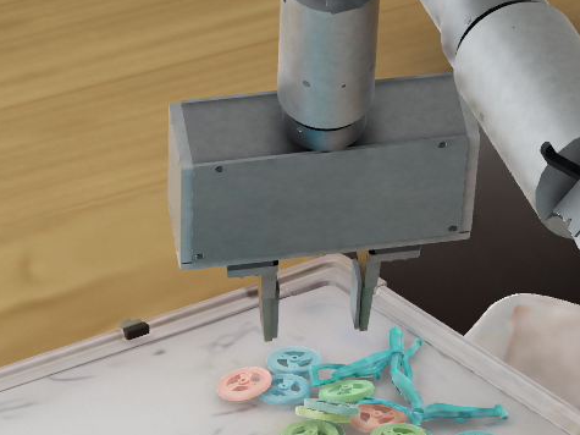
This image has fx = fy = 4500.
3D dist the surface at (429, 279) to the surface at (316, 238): 1.25 m
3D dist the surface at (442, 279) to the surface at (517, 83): 1.54 m
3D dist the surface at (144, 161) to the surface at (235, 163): 1.56 m
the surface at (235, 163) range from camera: 2.23 m
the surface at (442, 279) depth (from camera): 3.54 m
